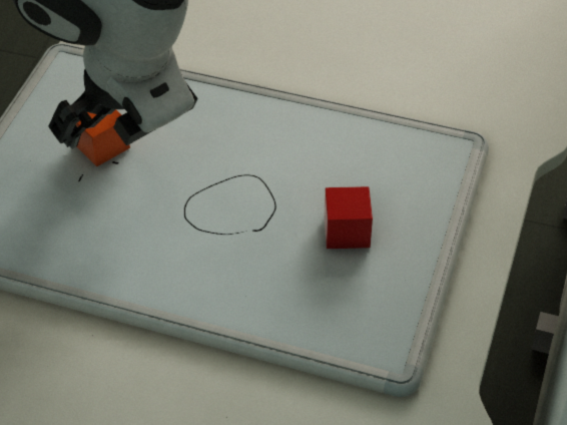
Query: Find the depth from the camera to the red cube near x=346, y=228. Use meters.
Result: 1.38
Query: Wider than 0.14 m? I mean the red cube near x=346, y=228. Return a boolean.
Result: False
